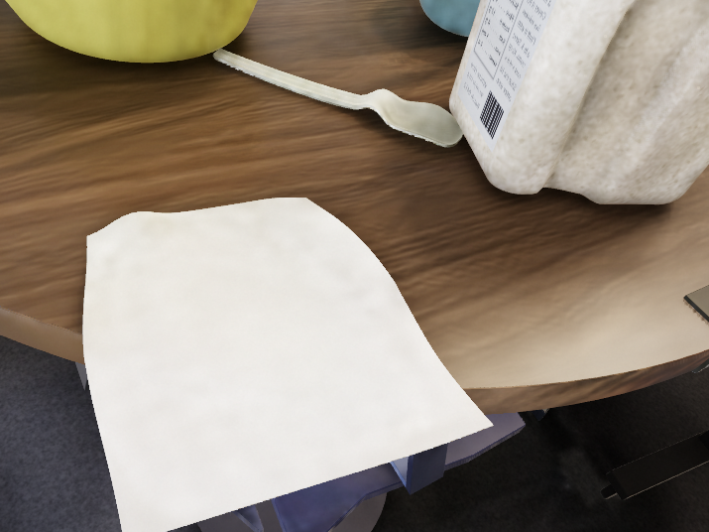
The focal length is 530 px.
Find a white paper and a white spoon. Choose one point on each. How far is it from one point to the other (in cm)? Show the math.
White paper: pixel (322, 373), depth ≈ 18.2 cm
White spoon: pixel (403, 117), depth ≈ 28.4 cm
Gap across the image ≈ 13.6 cm
Depth gap = 28.4 - 18.2 = 10.2 cm
Total distance = √(gap across the image² + depth gap²) = √(13.6² + 10.2²) = 17.0 cm
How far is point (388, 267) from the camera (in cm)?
21.9
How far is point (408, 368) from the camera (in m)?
0.188
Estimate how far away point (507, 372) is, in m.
0.197
